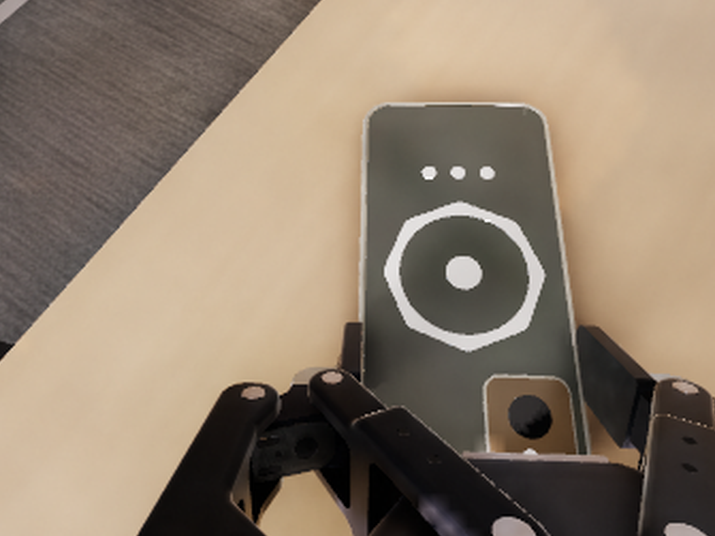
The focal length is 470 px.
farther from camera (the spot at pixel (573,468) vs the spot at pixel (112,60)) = The spot at pixel (112,60).
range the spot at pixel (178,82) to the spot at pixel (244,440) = 121 cm.
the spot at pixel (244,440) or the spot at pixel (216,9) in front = The spot at pixel (244,440).
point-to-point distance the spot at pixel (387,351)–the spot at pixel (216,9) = 131 cm.
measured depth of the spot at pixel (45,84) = 113 cm.
